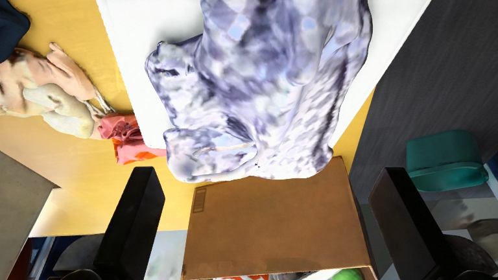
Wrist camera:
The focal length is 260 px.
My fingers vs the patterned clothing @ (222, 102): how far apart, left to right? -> left: 3.2 cm
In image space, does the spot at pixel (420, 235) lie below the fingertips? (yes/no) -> yes
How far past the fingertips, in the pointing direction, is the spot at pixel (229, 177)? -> 11.4 cm
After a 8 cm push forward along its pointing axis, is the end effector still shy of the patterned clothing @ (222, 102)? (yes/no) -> yes
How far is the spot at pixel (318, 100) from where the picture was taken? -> 26.3 cm
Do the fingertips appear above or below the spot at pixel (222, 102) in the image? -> below
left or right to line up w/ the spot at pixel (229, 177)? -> left
